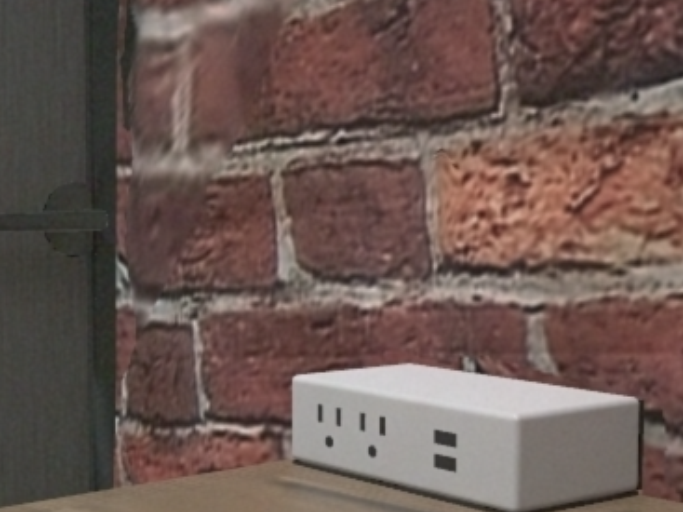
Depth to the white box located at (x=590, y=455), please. 60.2 cm
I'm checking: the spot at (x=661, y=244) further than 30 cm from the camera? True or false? true
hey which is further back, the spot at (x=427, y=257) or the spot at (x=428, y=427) the spot at (x=427, y=257)
